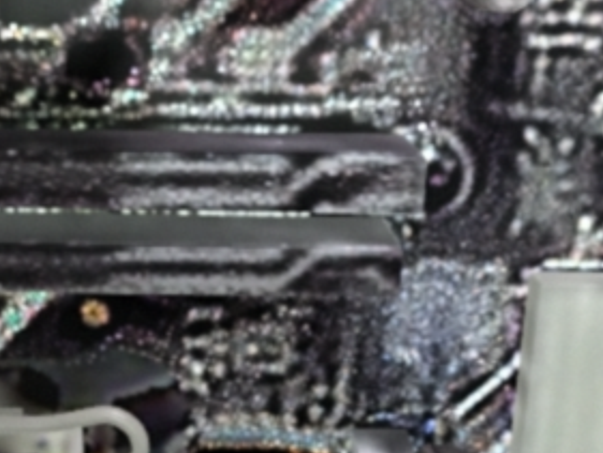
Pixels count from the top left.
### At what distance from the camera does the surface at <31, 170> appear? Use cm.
9.2 centimeters

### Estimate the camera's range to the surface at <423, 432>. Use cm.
11.8 centimeters

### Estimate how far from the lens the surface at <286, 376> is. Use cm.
11.5 centimeters

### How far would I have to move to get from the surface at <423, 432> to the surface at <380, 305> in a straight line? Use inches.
0.7 inches

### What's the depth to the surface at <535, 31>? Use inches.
4.2 inches

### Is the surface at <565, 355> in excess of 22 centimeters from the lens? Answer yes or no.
no

